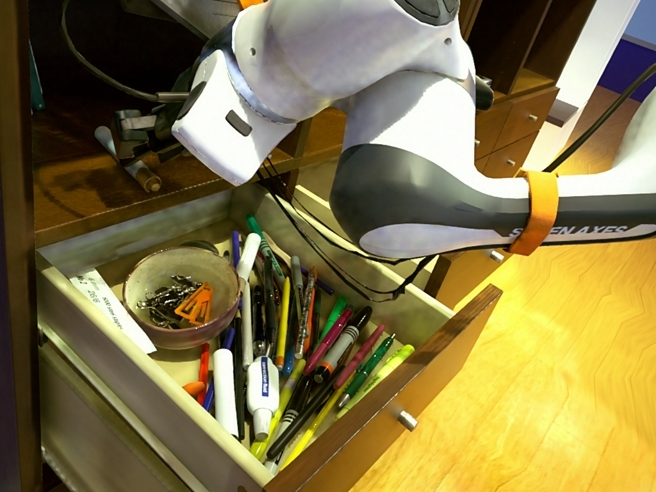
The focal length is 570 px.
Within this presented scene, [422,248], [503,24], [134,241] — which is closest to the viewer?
[422,248]

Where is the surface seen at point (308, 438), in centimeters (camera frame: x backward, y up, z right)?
(-50.7, -17.2, -1.7)

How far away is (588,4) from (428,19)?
1307 millimetres

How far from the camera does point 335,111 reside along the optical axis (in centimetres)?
88.4

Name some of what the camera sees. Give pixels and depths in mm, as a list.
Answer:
- board marker (222, 394): 494 mm
- white marker (247, 263): 647 mm

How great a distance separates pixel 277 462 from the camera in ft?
1.560

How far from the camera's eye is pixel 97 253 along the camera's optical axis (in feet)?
2.039

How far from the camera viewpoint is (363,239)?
0.386 meters

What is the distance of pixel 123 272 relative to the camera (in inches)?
24.95

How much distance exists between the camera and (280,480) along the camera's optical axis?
0.351 m

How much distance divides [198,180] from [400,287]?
0.939ft

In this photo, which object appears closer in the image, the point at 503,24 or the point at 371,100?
the point at 371,100

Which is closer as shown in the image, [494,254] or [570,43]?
[494,254]

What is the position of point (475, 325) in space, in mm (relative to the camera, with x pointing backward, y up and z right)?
(-565, -79, 147)

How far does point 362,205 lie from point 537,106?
120.4cm

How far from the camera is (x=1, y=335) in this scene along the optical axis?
514 millimetres

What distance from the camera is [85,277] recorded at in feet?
1.800

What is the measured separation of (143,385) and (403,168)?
0.874 ft
